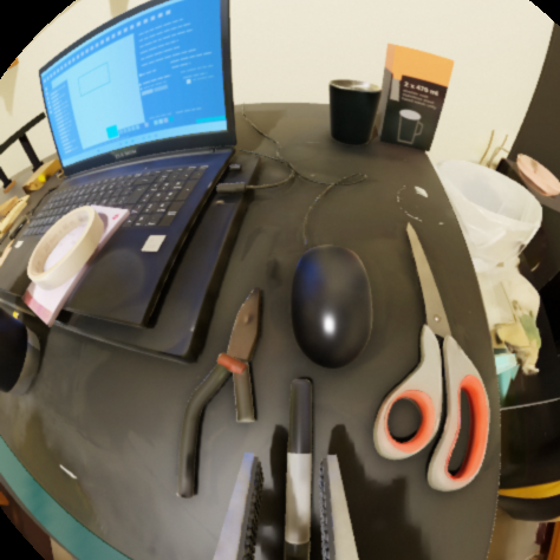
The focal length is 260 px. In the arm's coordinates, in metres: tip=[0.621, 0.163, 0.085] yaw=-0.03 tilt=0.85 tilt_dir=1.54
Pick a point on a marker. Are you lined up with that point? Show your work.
Marker: pixel (303, 487)
Spot straight below the gripper: (292, 465)
Gap right in the image ≈ 0.005 m
Gap up in the image ≈ -0.014 m
Image right, in the arm's axes = (cos(yaw), sin(yaw)) = (cos(-0.03), sin(-0.03)) = (1.000, -0.030)
Image up, in the arm's axes = (-sin(yaw), cos(yaw)) = (0.030, 1.000)
Move = gap right × image right + gap up × image up = 0.005 × (1.000, -0.030) + (-0.014) × (0.030, 1.000) = (0.005, -0.014) m
Target = tip + move = (0.621, 0.163) + (0.005, -0.014) = (0.626, 0.149) m
Distance to move = √(0.005² + (-0.014)²) = 0.015 m
Lined up (within 0.02 m)? 0.015 < 0.02, so yes
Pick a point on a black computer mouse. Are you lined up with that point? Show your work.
Black computer mouse: pixel (334, 275)
Spot straight below the gripper: (292, 465)
Gap right in the image ≈ 0.028 m
Gap up in the image ≈ 0.116 m
Image right, in the arm's axes = (cos(yaw), sin(yaw)) = (cos(-0.03), sin(-0.03)) = (1.000, -0.030)
Image up, in the arm's axes = (-sin(yaw), cos(yaw)) = (0.030, 1.000)
Move = gap right × image right + gap up × image up = 0.028 × (1.000, -0.030) + 0.116 × (0.030, 1.000) = (0.031, 0.115) m
Target = tip + move = (0.621, 0.163) + (0.031, 0.115) = (0.652, 0.278) m
Distance to move = √(0.031² + 0.115²) = 0.119 m
Lined up (within 0.02 m)? 0.119 ≥ 0.02, so no
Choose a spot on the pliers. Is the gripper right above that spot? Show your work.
Pliers: pixel (247, 342)
Spot straight below the gripper: (292, 465)
Gap right in the image ≈ -0.031 m
Gap up in the image ≈ 0.079 m
Image right, in the arm's axes = (cos(yaw), sin(yaw)) = (cos(-0.03), sin(-0.03)) = (1.000, -0.030)
Image up, in the arm's axes = (-sin(yaw), cos(yaw)) = (0.030, 1.000)
Move = gap right × image right + gap up × image up = -0.031 × (1.000, -0.030) + 0.079 × (0.030, 1.000) = (-0.029, 0.080) m
Target = tip + move = (0.621, 0.163) + (-0.029, 0.080) = (0.592, 0.243) m
Distance to move = √((-0.029)² + 0.080²) = 0.085 m
Lined up (within 0.02 m)? 0.085 ≥ 0.02, so no
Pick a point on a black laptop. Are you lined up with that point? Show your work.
Black laptop: pixel (142, 104)
Spot straight below the gripper: (292, 465)
Gap right in the image ≈ -0.201 m
Gap up in the image ≈ 0.344 m
Image right, in the arm's axes = (cos(yaw), sin(yaw)) = (cos(-0.03), sin(-0.03)) = (1.000, -0.030)
Image up, in the arm's axes = (-sin(yaw), cos(yaw)) = (0.030, 1.000)
Move = gap right × image right + gap up × image up = -0.201 × (1.000, -0.030) + 0.344 × (0.030, 1.000) = (-0.191, 0.350) m
Target = tip + move = (0.621, 0.163) + (-0.191, 0.350) = (0.430, 0.513) m
Distance to move = √((-0.191)² + 0.350²) = 0.399 m
Lined up (within 0.02 m)? 0.399 ≥ 0.02, so no
